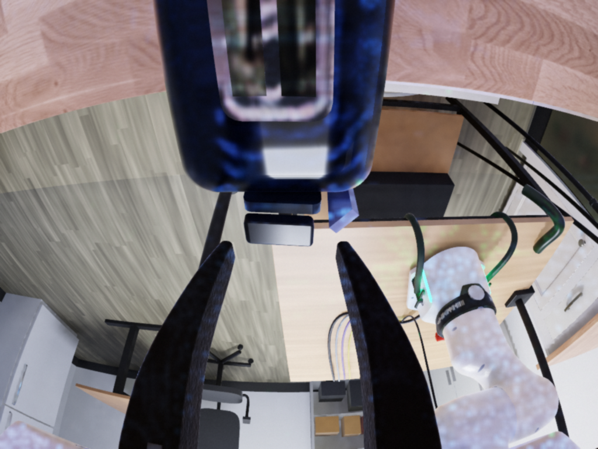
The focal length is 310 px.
(1) Estimate how far the spot at x=225, y=224 lies from the white drawer at x=576, y=306 in the physical scene. Report lengths in millimeters. Digits only.
Solution: 1764
(2) From the camera, how far is the white drawer at x=576, y=306? Report lengths in millimeters. Digits only.
Solution: 894
(3) Relative to the camera, is the spot at x=510, y=150 farther off than the spot at x=348, y=334?
Solution: yes
(4) Could you check if the spot at x=132, y=159 is closer to the camera than 800 millimeters?
Solution: no
(5) What is the depth value of the spot at x=587, y=123? Report lengths in millimeters. Digits only.
Solution: 801
(6) I want to know how far the spot at x=350, y=303 is from the camera. Report lengths in millimeters. Digits only.
Solution: 122
(7) Please compute the straight-line distance between the spot at x=587, y=123 and the spot at x=350, y=303. Report lengths in millimeters. Digits only.
Solution: 1385
